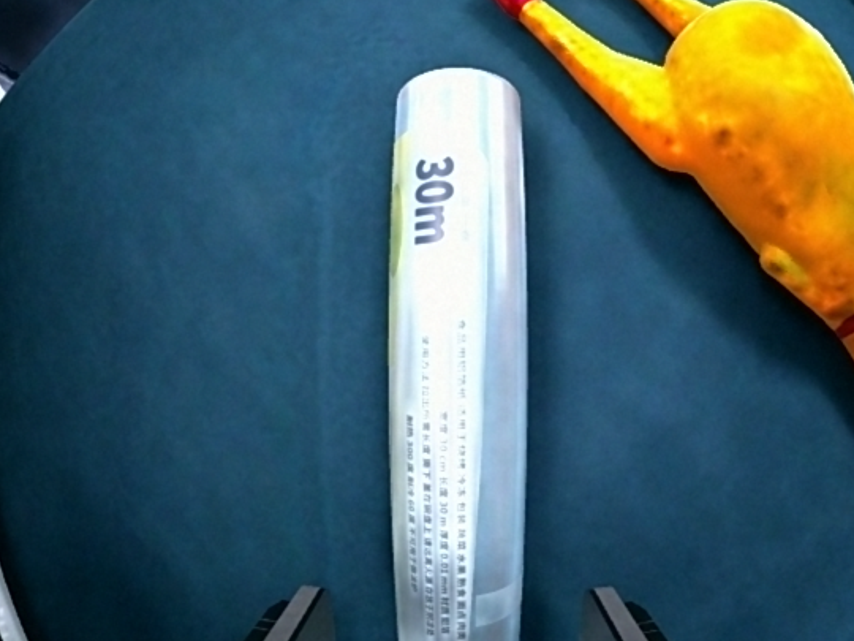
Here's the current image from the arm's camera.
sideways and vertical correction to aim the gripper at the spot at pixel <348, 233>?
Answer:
Approximately 36 mm to the left and 111 mm up.
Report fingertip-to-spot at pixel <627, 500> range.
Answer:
The gap is 73 mm.
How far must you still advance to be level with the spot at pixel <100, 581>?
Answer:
It's 35 mm.
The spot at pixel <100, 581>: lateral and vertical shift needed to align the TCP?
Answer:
Move 161 mm to the left and 37 mm down.
